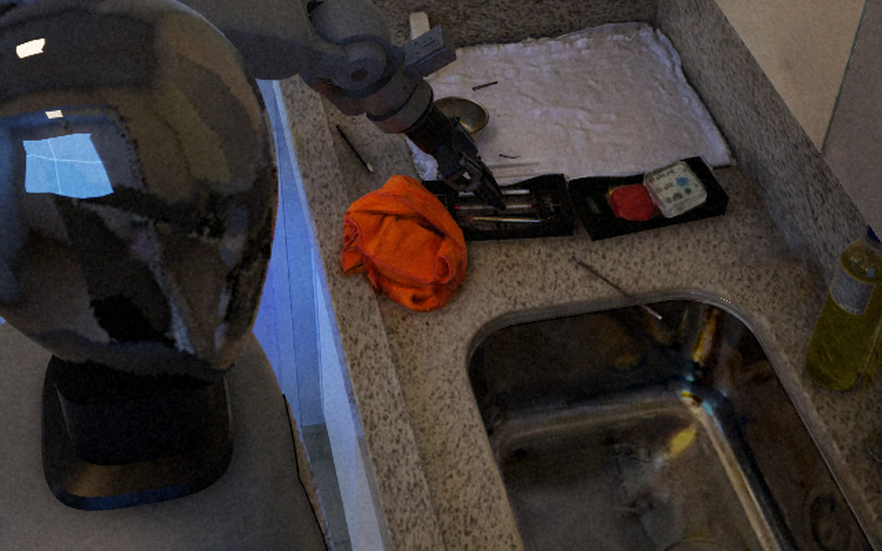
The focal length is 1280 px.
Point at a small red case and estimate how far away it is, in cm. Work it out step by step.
Pixel: (634, 200)
Edge pixels: (612, 208), (651, 200)
Apparent size = sqrt((651 - 612)**2 + (208 - 200)**2) = 40 px
Real size ~ 4.9 cm
Depth = focal length * real size / apparent size = 1280 * 4.9 / 40 = 156.8 cm
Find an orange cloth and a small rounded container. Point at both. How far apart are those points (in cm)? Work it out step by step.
Orange cloth: pixel (375, 232), depth ~ 145.3 cm
Small rounded container: pixel (686, 192), depth ~ 154.6 cm
Offset in the image plane ~ 37.4 cm
Depth offset = 154.6 - 145.3 = 9.3 cm
Distance = sqrt(offset in the image plane**2 + depth offset**2) = sqrt(37.4**2 + 9.3**2) = 38.5 cm
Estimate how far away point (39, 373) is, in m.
0.79
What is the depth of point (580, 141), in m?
1.68
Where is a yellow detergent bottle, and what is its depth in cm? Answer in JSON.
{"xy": [834, 360], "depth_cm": 135.3}
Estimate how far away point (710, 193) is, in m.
1.60
